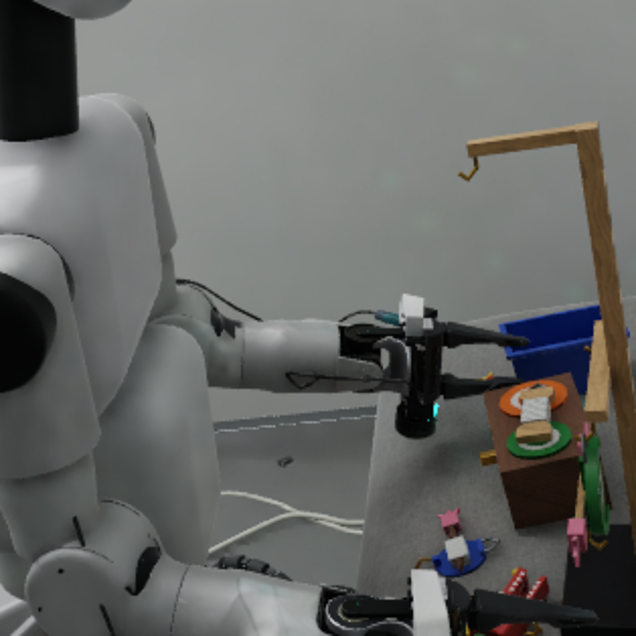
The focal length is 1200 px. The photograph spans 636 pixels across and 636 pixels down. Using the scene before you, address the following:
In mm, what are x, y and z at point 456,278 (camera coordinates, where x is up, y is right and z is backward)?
(59, 204, -1789)

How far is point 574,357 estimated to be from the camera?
47.93 inches

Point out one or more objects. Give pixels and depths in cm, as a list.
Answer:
- chest (549, 483): 103.3 cm

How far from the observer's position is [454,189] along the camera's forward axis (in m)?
1.731

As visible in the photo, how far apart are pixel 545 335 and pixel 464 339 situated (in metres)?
0.157

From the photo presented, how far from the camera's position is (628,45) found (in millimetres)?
1607

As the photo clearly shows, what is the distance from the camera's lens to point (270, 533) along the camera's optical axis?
5.912ft

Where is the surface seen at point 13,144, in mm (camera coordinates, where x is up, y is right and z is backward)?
(124, -219, -846)

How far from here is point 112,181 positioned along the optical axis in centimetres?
86.3

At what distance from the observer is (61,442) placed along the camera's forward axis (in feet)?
2.482

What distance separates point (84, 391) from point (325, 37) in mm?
1012

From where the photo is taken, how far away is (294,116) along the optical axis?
1724mm

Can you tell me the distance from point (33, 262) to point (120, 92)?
3.525 ft

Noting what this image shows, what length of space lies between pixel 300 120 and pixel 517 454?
817 millimetres

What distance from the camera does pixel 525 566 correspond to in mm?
1011
